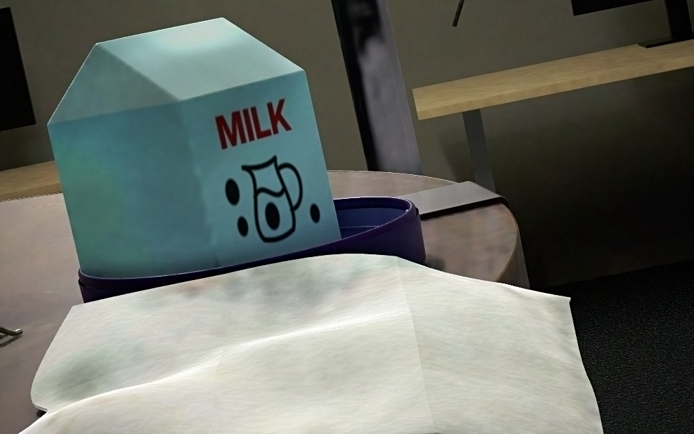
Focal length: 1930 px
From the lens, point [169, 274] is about 47 cm away.
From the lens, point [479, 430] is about 35 cm away.
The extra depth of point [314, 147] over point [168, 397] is 14 cm.
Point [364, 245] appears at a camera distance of 48 cm.
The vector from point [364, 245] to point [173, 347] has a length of 7 cm.
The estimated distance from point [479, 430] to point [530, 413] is 2 cm.
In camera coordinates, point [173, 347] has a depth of 43 cm.
